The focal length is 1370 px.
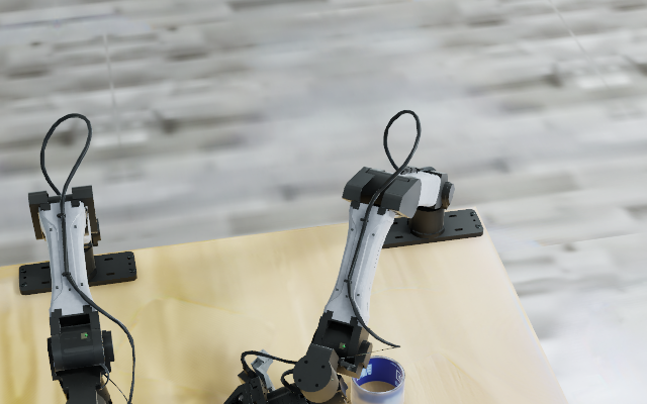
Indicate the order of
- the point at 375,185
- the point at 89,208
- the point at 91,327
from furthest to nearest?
the point at 375,185 > the point at 89,208 > the point at 91,327

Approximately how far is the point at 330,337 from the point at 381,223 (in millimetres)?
186

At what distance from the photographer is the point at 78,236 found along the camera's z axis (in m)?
1.911

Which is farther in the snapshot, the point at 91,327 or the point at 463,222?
the point at 463,222

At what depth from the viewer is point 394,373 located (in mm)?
2137

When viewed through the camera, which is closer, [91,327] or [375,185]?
[91,327]

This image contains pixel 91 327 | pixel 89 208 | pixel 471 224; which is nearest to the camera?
pixel 91 327

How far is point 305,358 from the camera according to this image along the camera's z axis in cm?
195.5

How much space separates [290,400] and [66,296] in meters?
0.373

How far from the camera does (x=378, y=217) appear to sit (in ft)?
6.683

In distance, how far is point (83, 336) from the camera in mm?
1828

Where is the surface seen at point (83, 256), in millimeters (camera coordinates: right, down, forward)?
(-334, 75, 1902)

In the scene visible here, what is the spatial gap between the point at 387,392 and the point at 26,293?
0.667 m

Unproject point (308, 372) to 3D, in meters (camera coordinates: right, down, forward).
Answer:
(-0.021, 0.242, 1.946)

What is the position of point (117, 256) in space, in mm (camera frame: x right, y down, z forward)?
(-360, 95, 2395)

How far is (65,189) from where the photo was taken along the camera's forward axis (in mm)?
1923

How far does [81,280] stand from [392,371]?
1.759 ft

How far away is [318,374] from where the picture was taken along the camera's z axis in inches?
76.47

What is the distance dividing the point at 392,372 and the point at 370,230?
9.78 inches

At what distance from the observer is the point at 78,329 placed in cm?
183.6

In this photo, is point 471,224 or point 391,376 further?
point 471,224

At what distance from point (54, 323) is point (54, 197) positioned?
0.247 meters

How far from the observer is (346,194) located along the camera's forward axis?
2051 mm
